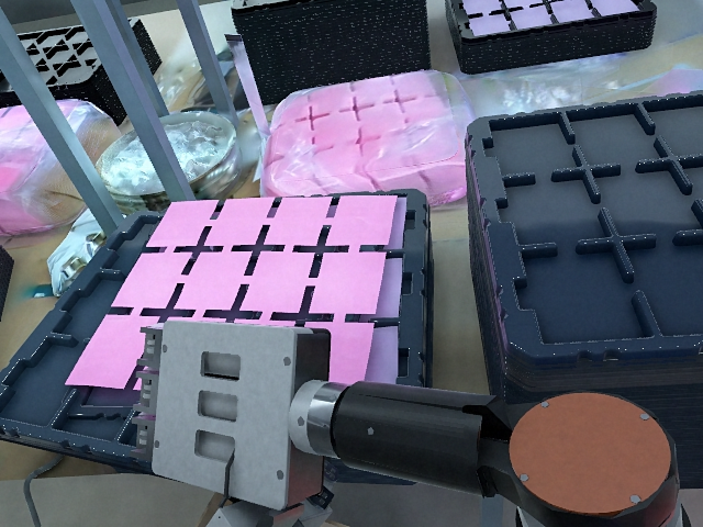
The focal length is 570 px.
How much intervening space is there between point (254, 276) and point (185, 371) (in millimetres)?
314

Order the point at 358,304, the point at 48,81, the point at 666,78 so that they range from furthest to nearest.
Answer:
the point at 48,81 > the point at 666,78 > the point at 358,304

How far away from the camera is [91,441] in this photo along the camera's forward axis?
0.550 meters

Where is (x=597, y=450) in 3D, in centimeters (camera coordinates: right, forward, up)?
(10.4, 23.9, -7.9)

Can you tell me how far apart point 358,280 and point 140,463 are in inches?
11.34

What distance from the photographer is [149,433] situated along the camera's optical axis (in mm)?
379

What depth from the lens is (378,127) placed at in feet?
3.125

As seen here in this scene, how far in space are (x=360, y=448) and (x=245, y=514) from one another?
0.099 meters

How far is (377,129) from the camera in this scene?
3.117 feet

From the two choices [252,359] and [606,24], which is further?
[606,24]

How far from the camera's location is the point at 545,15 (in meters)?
1.184

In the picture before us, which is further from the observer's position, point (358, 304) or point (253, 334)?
point (358, 304)

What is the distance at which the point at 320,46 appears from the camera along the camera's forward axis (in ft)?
3.800

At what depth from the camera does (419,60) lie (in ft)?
3.863

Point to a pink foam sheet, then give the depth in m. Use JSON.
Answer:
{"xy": [237, 219], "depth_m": 0.757}

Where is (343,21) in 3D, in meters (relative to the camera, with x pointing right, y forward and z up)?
(-0.016, 1.119, 0.479)

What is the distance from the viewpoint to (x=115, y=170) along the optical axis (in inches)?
40.61

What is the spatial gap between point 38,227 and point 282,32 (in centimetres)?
59.8
